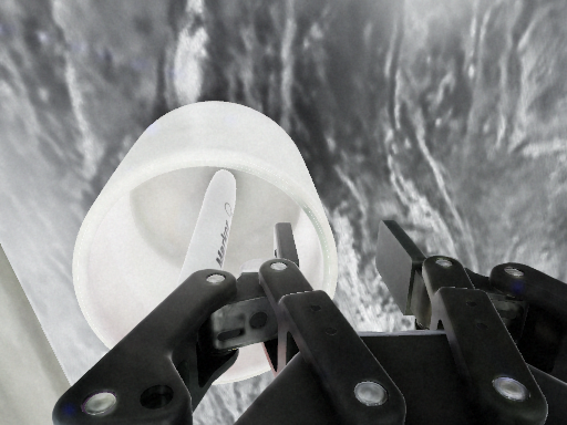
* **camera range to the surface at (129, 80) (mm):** 216
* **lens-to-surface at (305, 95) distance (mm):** 229
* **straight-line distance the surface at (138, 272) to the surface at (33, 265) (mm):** 90
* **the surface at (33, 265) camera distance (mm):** 244
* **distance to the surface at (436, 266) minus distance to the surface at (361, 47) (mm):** -98
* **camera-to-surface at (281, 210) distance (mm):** 239
